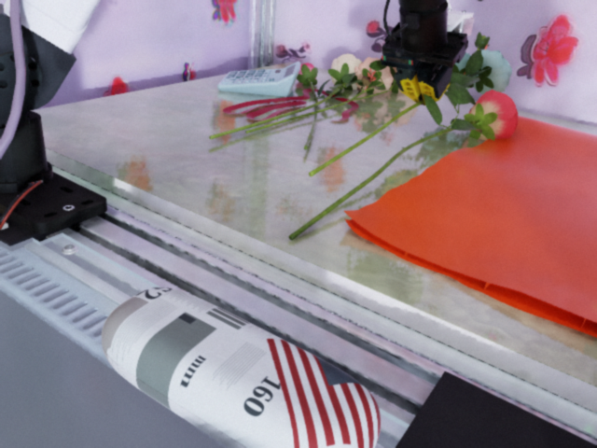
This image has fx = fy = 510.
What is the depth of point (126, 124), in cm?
69.1
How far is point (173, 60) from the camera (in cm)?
101.0
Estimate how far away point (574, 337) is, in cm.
35.7
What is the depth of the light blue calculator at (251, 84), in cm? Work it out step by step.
Real size ~ 13.7 cm
Edges: (219, 89), (296, 78)
Size in pixels = sqrt((296 - 219)**2 + (89 - 78)**2) = 78 px
Distance = focal length * real size / size in pixels = 510 * 13.7 / 78 = 89.6 cm
